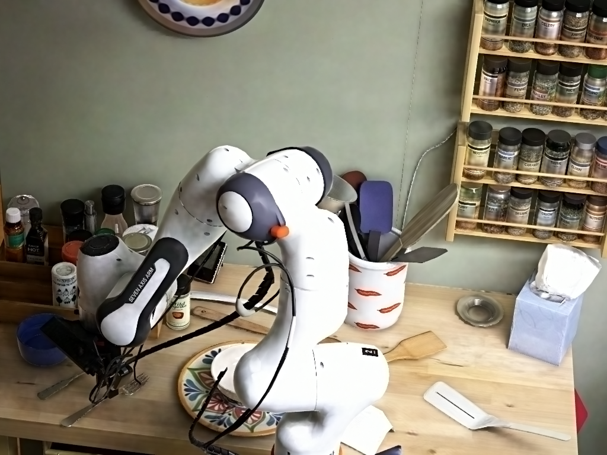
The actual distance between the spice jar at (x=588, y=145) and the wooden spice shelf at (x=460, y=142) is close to 0.24 meters.
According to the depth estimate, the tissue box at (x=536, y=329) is 3.10 meters from the camera.
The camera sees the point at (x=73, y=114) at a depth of 3.15 meters.
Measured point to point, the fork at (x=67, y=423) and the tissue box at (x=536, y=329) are 0.93 meters apart.
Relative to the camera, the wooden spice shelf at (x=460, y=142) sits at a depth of 2.99 meters.
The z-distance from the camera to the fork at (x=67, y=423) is 2.92 meters.
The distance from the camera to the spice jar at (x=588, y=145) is 2.98 meters.
